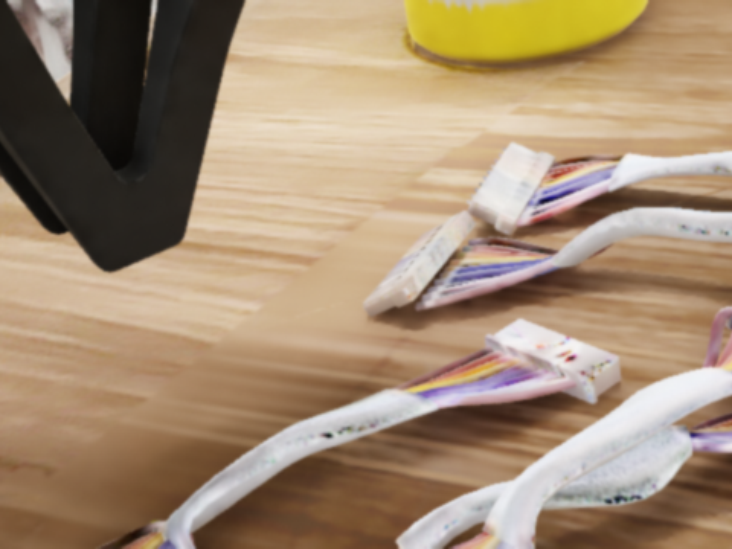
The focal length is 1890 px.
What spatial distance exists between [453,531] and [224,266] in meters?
0.12

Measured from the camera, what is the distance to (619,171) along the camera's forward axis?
360mm

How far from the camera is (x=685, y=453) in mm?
271

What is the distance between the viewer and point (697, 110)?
39.6 cm

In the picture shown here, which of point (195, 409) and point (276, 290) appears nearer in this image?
point (195, 409)

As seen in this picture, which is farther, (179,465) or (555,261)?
(555,261)

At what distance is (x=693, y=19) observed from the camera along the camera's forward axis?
0.44m

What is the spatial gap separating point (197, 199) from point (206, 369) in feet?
0.23

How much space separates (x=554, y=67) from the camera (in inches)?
16.87

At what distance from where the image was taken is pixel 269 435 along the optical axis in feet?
1.03

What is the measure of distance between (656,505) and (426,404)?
0.04 m

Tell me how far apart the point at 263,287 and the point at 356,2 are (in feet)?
0.49

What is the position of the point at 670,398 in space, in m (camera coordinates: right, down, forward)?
(0.044, 0.018, 0.273)

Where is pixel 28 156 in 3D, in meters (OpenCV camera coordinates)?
(-0.048, -0.017, 0.270)

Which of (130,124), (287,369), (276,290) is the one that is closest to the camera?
(130,124)

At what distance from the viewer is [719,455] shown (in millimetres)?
288

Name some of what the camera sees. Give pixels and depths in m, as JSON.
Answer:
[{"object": "wire connector", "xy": [523, 356], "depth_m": 0.313}]

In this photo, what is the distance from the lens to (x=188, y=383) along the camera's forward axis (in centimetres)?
33.2
